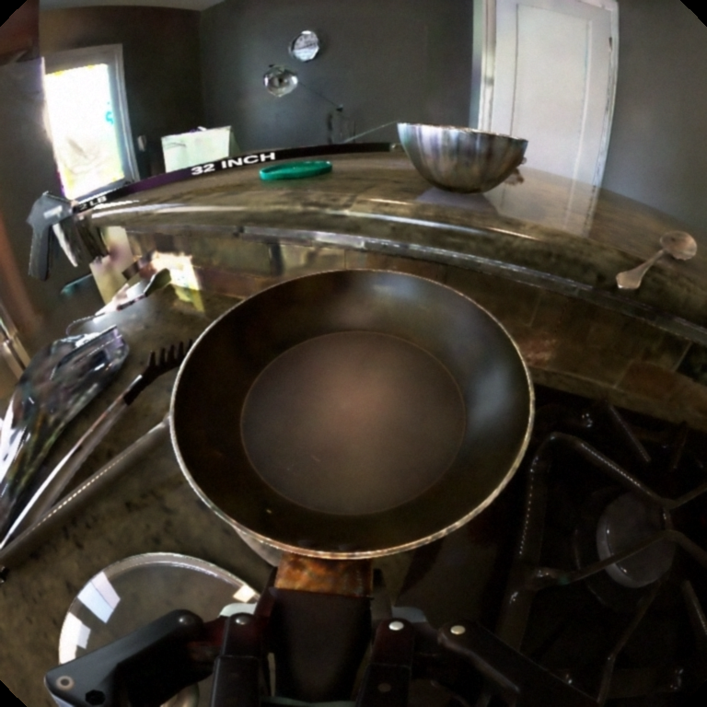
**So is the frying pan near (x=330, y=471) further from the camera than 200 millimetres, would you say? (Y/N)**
N

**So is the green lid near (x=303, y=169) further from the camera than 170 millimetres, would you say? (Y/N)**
Y

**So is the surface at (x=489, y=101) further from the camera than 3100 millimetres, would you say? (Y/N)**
N

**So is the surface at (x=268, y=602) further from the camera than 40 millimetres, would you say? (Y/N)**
Y

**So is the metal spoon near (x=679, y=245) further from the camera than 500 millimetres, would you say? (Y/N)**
N

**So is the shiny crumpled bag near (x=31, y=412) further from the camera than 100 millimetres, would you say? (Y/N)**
Y

